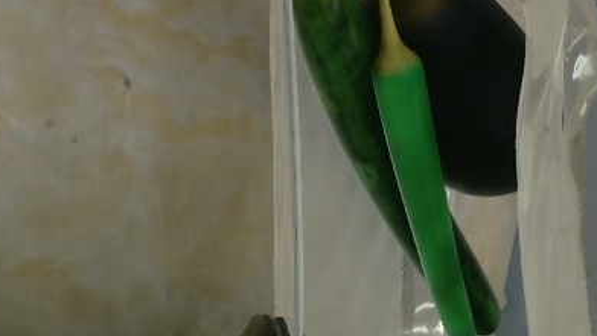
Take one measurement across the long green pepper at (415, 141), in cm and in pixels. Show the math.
Real size ≈ 1.7 cm
Edge pixels: (388, 147), (435, 138)
Size in the image = sqrt((435 - 388)^2 + (147 - 138)^2) = 48 px
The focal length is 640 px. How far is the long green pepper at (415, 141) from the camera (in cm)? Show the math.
Distance = focal length * real size / size in the image = 640 * 1.7 / 48 = 22.7 cm
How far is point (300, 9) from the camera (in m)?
0.21
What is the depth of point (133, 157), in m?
0.23
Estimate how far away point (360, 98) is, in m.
0.23
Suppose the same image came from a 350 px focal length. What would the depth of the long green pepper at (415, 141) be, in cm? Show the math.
Distance = focal length * real size / size in the image = 350 * 1.7 / 48 = 12.4 cm
